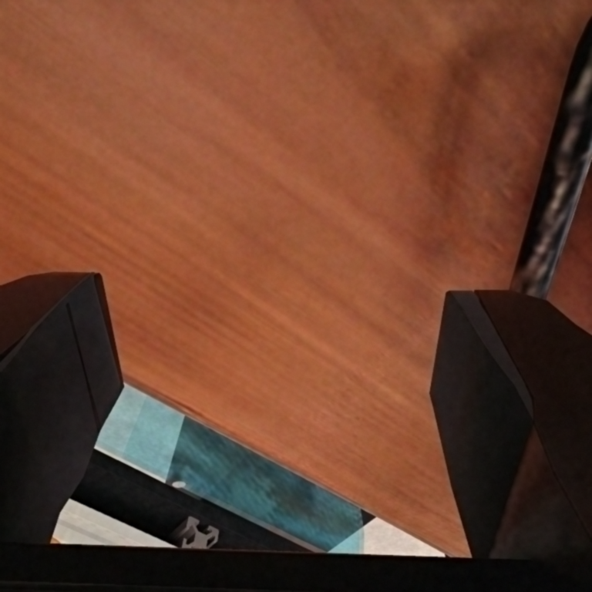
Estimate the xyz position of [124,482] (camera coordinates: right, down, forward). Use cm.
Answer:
(-8.5, 9.2, 24.0)

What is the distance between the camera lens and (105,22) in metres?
0.117

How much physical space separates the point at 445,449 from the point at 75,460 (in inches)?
1.96

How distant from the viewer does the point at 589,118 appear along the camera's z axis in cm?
9.2

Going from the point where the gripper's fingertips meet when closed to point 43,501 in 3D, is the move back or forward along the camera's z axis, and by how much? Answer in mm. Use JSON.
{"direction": "back", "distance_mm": 23}

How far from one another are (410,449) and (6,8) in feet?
0.610

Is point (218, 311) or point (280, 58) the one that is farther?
point (218, 311)

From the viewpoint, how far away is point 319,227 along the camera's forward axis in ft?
0.468

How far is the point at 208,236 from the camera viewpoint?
14.5 centimetres

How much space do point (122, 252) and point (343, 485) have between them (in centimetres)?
12.7

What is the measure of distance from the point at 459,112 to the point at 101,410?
0.362 ft

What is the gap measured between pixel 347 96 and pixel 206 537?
0.733ft

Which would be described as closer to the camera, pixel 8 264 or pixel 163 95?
pixel 163 95

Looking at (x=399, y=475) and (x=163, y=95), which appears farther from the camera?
(x=399, y=475)

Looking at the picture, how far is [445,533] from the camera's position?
21.5cm

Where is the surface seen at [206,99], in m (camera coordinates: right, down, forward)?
(-0.023, -0.051, 0.125)

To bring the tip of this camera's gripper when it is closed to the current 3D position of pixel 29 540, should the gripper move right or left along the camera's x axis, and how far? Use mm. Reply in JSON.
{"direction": "left", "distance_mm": 25}

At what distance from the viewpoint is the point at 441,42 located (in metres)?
0.118

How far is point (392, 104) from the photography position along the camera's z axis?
125mm

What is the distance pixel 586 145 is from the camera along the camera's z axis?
94mm

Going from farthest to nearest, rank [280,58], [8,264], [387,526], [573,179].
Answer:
[387,526] > [8,264] > [280,58] > [573,179]

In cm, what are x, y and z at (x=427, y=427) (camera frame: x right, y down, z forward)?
(4.9, 4.9, 18.3)

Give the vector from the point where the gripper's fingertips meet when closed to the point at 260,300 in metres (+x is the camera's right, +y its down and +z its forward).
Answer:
(-0.008, -0.007, 0.077)

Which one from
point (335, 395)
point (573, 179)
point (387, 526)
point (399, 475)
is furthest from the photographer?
point (387, 526)

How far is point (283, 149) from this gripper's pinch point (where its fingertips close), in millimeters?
72

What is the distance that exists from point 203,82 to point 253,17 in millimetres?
20

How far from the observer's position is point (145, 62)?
0.121m
